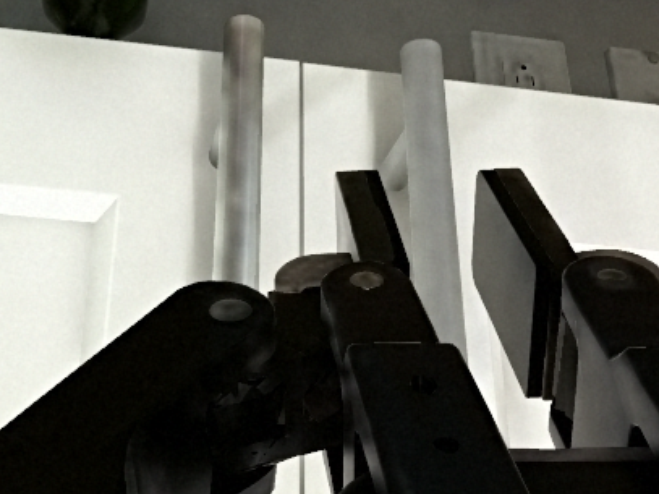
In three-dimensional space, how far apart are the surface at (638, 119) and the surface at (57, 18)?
They're about 15.5 inches apart.

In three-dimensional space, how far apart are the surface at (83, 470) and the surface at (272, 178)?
They're about 8.1 inches apart.

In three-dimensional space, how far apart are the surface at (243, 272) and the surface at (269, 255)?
They're about 1.7 inches apart.

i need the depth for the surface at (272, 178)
Close to 11.6 inches.

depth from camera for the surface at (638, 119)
That's 13.3 inches.

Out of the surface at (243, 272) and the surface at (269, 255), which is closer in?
The surface at (243, 272) is closer.

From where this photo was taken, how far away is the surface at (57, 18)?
Maybe 23.6 inches.

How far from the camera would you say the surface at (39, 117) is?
I'd estimate 11.2 inches.

